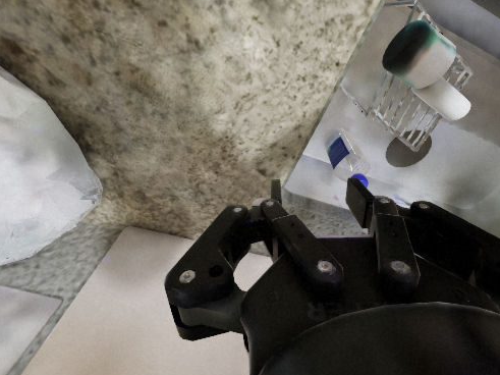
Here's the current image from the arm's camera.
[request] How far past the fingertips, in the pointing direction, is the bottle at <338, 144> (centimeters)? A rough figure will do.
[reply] ~30 centimeters.
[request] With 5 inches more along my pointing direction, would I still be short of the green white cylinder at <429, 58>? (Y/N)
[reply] N.
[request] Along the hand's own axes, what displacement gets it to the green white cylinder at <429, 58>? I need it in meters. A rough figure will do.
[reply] 0.13 meters right, 0.10 meters up, 0.09 meters forward.
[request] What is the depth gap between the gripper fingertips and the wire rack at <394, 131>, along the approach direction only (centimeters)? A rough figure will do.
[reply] ~17 centimeters.
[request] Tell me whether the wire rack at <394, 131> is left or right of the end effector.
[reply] Right.
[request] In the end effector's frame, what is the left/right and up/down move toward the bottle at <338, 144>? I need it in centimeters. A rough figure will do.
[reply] 11 centimeters right, 3 centimeters down.
